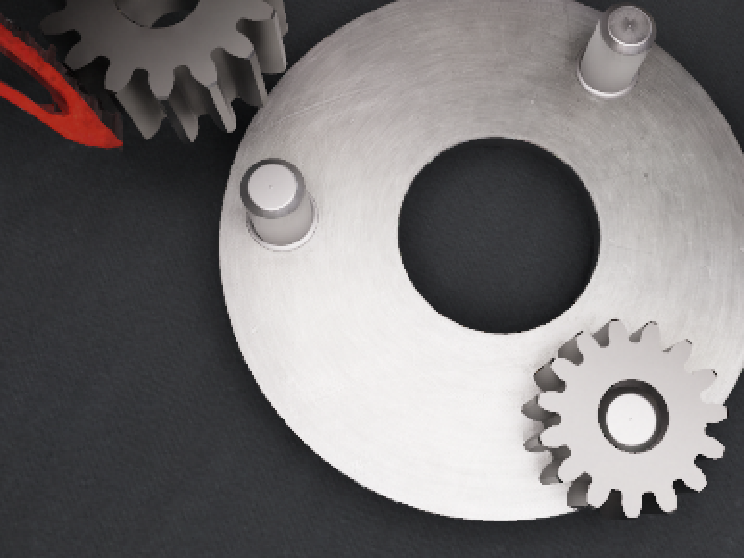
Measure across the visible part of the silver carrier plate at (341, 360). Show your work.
Physical span ≈ 13.6 cm
Opposite edges: (271, 404), (704, 90)
Span in the image = sqrt((704 - 271)^2 + (404 - 90)^2) = 535 px
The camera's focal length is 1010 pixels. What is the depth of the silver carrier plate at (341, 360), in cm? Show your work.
Depth = focal length * physical span / span in the image = 1010 * 13.6 / 535 = 25.7 cm
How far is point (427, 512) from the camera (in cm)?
23.8
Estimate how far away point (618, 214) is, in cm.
25.6
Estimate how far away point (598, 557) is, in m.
0.24
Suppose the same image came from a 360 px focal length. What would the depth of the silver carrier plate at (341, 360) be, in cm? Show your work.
Depth = focal length * physical span / span in the image = 360 * 13.6 / 535 = 9.2 cm
